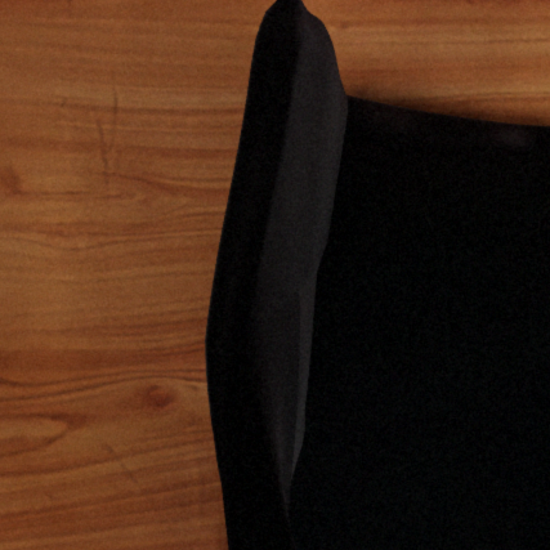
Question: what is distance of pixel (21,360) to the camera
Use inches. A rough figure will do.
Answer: Maybe 10 in.

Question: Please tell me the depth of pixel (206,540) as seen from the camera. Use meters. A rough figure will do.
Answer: Roughly 0.27 m.

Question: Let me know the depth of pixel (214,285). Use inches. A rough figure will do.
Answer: 5 in or so.

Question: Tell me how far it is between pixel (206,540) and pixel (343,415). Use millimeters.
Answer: Just about 67 mm.

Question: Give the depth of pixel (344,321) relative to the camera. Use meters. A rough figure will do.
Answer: The depth is 0.25 m.

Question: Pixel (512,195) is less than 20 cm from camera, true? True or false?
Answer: false

